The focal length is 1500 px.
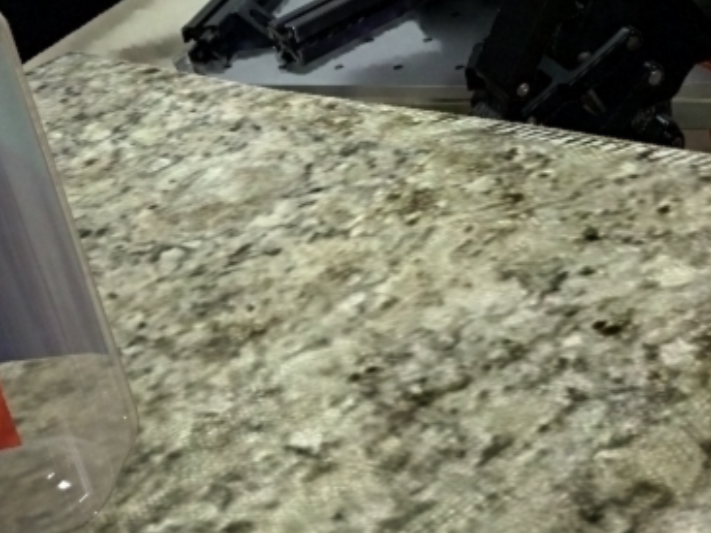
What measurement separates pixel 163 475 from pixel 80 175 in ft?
0.785

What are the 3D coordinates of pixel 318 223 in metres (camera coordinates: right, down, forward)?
(-0.013, -0.015, 0.541)

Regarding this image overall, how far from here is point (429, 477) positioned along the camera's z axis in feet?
1.285

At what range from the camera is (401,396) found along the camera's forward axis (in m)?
0.429

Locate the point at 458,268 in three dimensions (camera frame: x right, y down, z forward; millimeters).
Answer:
(34, 1, 489)

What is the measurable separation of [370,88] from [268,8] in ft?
0.549

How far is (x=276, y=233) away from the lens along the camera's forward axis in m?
0.541

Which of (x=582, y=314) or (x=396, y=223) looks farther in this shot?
(x=396, y=223)

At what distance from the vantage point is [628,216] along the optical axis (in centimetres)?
49.7

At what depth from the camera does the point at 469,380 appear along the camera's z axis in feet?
1.406

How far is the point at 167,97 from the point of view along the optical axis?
27.20 inches

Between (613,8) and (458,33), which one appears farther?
(458,33)

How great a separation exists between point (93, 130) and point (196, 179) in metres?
0.093

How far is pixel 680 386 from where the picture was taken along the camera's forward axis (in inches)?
15.89

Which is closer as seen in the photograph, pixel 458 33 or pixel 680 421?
pixel 680 421

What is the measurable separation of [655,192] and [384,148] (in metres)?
0.124

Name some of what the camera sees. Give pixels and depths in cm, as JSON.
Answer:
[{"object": "bottle", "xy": [33, 369], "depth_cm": 37.9}]

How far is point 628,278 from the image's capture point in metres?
0.461
